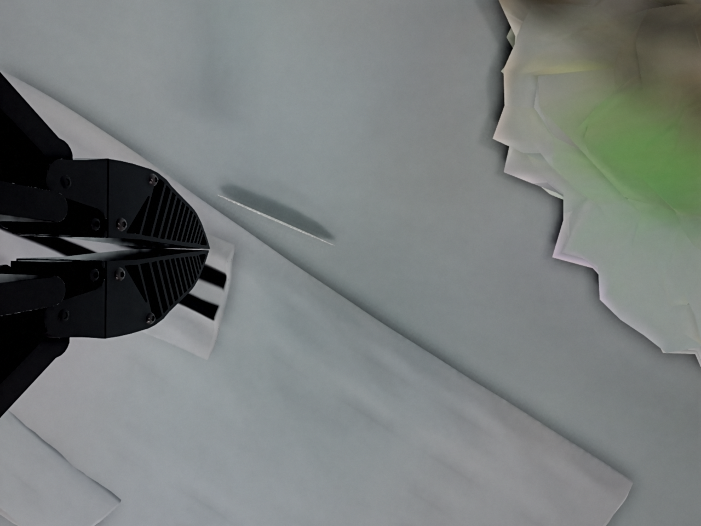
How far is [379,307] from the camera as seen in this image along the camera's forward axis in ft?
0.74

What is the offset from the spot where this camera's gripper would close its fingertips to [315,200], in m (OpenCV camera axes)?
(0.055, -0.026, 0.039)

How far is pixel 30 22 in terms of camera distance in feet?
0.71

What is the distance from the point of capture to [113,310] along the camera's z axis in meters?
0.12

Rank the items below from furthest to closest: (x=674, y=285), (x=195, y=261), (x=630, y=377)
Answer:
(x=630, y=377), (x=674, y=285), (x=195, y=261)

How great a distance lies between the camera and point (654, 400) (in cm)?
22.1

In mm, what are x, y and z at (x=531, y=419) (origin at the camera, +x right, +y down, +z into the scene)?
(93, 81, 218)

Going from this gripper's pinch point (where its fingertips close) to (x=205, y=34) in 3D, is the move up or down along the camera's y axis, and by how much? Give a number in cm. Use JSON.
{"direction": "up", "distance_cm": 10.7}

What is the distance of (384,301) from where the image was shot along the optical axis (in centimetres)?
22.6

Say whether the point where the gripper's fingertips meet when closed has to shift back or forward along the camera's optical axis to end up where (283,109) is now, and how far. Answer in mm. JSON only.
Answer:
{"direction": "forward", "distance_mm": 32}

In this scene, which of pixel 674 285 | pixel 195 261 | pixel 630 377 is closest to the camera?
pixel 195 261

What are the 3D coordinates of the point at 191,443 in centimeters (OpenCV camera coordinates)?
(-8.8, 10.0, 23.3)

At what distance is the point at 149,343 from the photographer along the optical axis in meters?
0.23

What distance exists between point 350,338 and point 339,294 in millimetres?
25

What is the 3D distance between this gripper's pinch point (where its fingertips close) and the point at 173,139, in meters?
0.07

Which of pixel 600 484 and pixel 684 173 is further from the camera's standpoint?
pixel 600 484

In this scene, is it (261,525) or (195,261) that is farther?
(261,525)

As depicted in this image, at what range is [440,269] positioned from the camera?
0.22 metres

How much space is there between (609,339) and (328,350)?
14.4cm

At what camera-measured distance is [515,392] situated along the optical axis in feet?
0.75

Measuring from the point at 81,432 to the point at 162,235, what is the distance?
0.543 feet

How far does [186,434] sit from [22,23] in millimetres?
231

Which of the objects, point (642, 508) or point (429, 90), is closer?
point (429, 90)

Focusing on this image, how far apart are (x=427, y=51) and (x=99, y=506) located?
0.31 m

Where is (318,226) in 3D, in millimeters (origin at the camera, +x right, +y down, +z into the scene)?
(-17, -19, 221)

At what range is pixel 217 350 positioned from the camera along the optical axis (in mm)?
223

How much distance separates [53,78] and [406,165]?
19.0 centimetres
